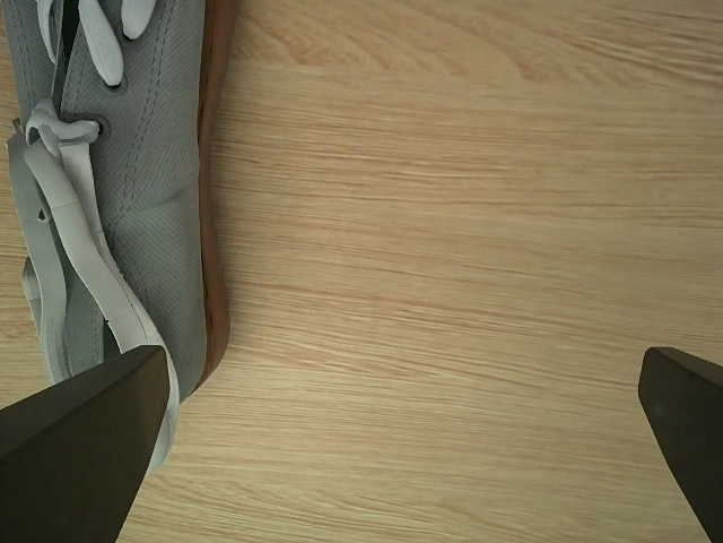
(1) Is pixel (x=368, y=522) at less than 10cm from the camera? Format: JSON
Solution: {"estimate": false}
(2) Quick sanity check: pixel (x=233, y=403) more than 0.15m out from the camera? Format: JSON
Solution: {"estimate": true}
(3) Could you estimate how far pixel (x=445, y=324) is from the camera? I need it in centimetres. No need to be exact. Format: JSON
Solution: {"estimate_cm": 27}
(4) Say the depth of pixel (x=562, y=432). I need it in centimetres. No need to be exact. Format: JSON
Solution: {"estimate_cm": 28}
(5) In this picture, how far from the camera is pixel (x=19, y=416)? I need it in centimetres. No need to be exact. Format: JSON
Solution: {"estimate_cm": 8}
